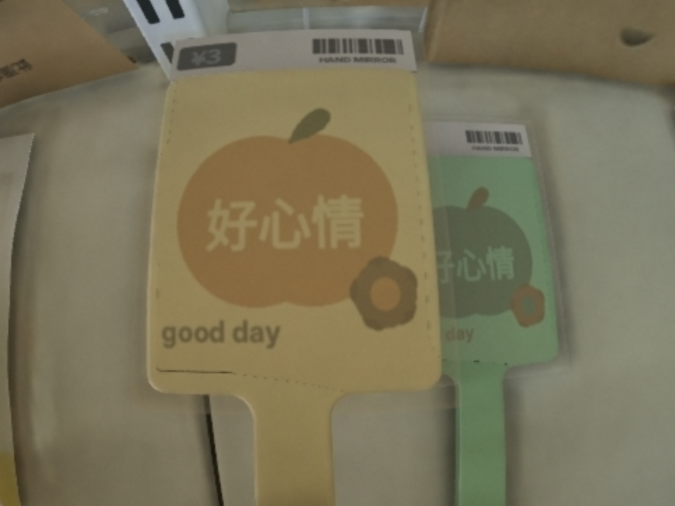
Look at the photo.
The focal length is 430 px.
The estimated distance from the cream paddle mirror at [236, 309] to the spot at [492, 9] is 16.3 centimeters.
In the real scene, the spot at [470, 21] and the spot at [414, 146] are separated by 10.1 centimeters, point to point.
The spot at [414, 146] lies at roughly 11.3 centimeters from the camera.
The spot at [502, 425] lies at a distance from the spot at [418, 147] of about 11.6 centimeters.
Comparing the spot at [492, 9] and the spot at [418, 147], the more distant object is the spot at [492, 9].
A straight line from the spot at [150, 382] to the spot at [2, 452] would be 13.8 centimeters long.
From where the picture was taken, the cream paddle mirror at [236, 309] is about 10.2 centimeters away.
